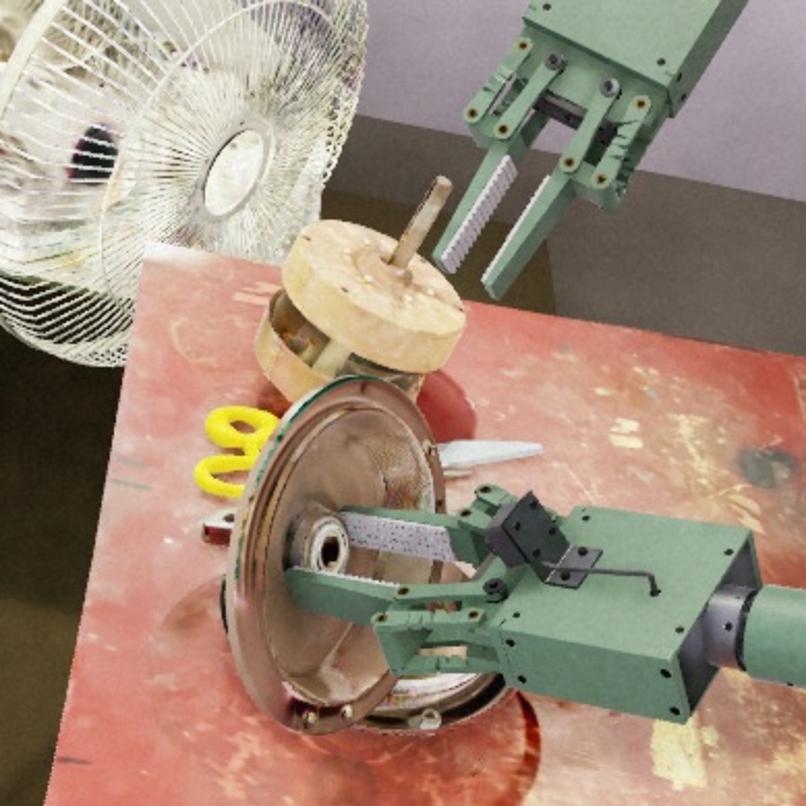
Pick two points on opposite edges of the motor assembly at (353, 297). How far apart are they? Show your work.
Physical size ~ 13.4 cm
Edge pixels: (267, 307), (451, 286)
Apparent size = sqrt((451 - 267)**2 + (307 - 286)**2) = 185 px
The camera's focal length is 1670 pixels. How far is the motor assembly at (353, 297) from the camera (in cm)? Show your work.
Depth = focal length * physical size / apparent size = 1670 * 13.4 / 185 = 121.0 cm
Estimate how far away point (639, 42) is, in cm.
88.2
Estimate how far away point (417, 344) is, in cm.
114.3
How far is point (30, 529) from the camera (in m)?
2.12
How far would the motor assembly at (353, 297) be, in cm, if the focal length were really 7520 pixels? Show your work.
Depth = focal length * physical size / apparent size = 7520 * 13.4 / 185 = 544.7 cm
